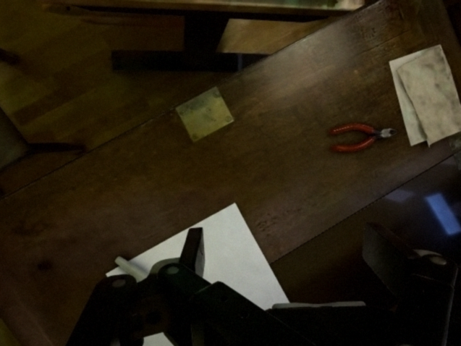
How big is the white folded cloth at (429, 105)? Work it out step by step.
Real size ≈ 17.0 cm
Edge pixels: (413, 53), (440, 138)
Apparent size = √((440 - 413)² + (138 - 53)²) = 89 px
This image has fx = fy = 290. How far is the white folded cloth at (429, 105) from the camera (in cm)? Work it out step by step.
Depth = focal length · real size / apparent size = 290 · 17.0 / 89 = 55.4 cm
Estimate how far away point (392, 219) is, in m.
0.58
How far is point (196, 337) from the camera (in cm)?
9.2
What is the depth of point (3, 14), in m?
1.12
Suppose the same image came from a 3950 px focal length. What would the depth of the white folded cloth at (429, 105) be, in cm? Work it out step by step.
Depth = focal length · real size / apparent size = 3950 · 17.0 / 89 = 754.5 cm
